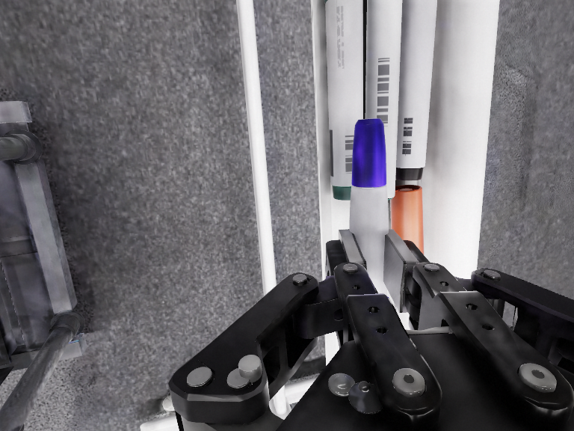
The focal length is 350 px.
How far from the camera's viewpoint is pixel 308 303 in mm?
115

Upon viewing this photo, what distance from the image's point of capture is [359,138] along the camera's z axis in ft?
0.479

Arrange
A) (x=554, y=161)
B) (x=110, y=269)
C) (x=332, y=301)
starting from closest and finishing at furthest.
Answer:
(x=332, y=301), (x=110, y=269), (x=554, y=161)

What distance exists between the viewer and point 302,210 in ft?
3.368

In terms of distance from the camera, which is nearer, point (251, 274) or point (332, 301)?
point (332, 301)

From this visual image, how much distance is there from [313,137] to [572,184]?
104.4cm

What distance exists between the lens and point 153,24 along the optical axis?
82.1 cm

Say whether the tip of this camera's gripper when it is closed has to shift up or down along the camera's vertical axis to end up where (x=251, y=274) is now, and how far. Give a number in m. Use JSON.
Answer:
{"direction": "down", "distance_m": 0.158}

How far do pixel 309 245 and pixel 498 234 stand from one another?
28.58 inches

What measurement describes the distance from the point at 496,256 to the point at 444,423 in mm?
1416

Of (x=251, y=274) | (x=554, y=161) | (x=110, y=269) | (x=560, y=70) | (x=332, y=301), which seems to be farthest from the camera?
(x=554, y=161)

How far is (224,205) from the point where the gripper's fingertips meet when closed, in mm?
823

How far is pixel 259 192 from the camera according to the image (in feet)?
2.657

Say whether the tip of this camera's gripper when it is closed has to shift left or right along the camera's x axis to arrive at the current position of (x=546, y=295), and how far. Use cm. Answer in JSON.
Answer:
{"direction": "right", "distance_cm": 4.1}

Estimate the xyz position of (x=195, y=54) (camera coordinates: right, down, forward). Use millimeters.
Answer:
(-223, -393, 858)

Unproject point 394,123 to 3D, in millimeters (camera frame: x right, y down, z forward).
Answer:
(55, -47, 177)

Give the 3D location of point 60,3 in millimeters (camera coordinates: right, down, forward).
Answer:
(-490, -458, 768)

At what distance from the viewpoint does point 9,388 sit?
0.930 m

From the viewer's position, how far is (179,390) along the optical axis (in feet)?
0.257

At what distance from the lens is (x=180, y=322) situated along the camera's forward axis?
3.312ft

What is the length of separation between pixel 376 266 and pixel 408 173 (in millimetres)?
61

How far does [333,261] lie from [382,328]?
5.6 cm

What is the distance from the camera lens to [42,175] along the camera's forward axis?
0.778 meters

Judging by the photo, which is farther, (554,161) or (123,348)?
(554,161)

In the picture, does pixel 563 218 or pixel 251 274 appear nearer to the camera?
pixel 251 274

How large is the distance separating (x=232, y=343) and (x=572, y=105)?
1.559 m

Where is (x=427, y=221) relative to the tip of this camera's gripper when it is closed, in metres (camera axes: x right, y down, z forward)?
(0.048, -0.011, 0.045)
